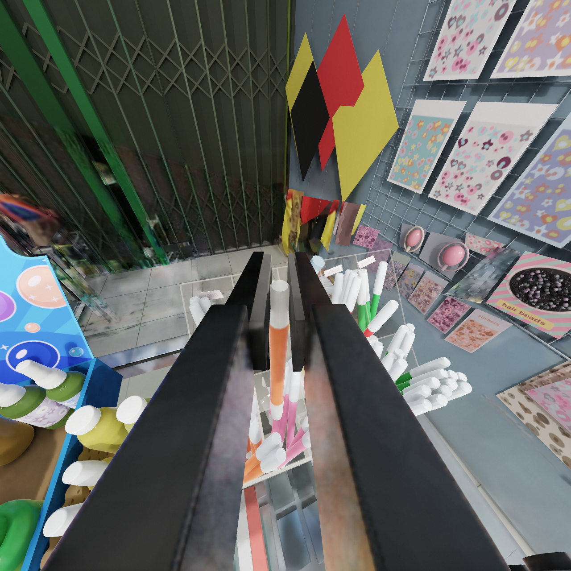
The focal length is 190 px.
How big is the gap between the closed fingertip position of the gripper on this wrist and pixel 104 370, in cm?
33.0

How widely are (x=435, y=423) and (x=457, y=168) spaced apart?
4.405 ft

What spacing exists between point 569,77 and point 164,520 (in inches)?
40.53

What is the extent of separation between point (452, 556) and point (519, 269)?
37.94 inches

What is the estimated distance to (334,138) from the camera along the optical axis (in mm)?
1188

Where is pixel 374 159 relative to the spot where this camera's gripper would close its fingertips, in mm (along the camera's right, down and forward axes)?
(462, -650, 930)

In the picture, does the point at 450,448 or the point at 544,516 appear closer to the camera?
the point at 544,516

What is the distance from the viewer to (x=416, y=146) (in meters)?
0.802

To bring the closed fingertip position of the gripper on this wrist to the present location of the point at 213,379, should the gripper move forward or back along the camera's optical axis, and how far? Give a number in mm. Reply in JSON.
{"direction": "back", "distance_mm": 57}

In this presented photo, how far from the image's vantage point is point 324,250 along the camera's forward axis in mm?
1774

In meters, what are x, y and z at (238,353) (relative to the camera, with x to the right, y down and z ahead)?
(-0.007, 0.010, 0.029)

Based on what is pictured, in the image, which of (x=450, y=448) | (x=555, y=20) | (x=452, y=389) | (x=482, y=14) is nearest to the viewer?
(x=452, y=389)

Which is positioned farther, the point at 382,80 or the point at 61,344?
the point at 382,80

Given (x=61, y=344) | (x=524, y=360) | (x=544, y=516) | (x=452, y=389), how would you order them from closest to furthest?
(x=452, y=389) < (x=61, y=344) < (x=524, y=360) < (x=544, y=516)

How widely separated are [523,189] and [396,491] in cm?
95.3

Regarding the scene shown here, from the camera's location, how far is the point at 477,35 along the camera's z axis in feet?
1.889

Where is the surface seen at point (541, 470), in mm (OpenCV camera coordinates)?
(991, 716, 753)

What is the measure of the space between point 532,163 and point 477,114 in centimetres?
23.1

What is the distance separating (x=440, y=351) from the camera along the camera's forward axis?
100.7 cm

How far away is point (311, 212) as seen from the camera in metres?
1.759

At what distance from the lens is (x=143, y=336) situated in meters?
1.533

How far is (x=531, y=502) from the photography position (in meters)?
0.812

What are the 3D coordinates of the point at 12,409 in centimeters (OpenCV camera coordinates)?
(-28.6, 12.9, 20.3)

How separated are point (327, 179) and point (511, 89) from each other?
0.989 metres

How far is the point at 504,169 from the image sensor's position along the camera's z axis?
601 millimetres

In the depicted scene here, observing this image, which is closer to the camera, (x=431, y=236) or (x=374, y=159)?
(x=431, y=236)

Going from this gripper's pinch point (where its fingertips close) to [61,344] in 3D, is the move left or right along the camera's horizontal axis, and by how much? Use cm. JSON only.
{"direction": "left", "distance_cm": 27.4}
